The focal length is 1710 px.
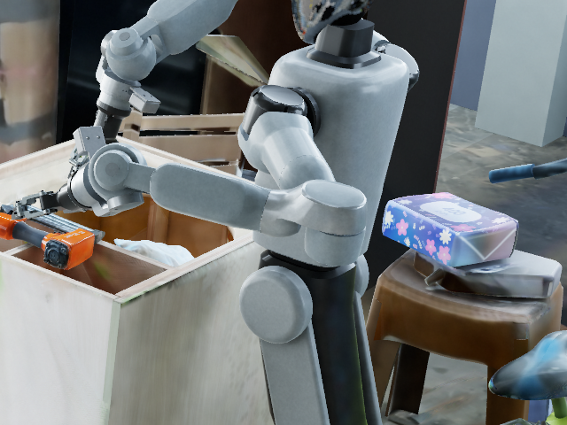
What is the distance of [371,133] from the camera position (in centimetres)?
302.9

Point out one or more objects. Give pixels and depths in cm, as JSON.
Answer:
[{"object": "floral package", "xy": [454, 222], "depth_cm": 396.8}, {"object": "orange nail gun", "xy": [76, 251], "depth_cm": 326.5}]

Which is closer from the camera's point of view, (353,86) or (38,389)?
(353,86)

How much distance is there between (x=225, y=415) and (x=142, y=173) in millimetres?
1049

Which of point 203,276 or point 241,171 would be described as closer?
point 203,276

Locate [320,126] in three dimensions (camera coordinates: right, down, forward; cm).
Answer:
(6.4, -15.1, 299.2)

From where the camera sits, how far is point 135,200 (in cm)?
269.6

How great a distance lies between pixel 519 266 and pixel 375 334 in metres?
0.374

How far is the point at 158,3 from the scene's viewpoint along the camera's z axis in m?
3.290

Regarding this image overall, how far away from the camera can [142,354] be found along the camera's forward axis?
321.8 cm

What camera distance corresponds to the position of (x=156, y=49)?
332.1cm

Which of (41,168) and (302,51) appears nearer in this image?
(302,51)

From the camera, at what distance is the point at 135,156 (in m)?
2.694

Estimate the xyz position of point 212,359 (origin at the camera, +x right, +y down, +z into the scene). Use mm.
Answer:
(-144, 297, 3466)

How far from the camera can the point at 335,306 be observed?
125.58 inches

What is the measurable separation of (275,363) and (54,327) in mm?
419

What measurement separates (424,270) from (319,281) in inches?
36.32

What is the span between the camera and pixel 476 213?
4037mm
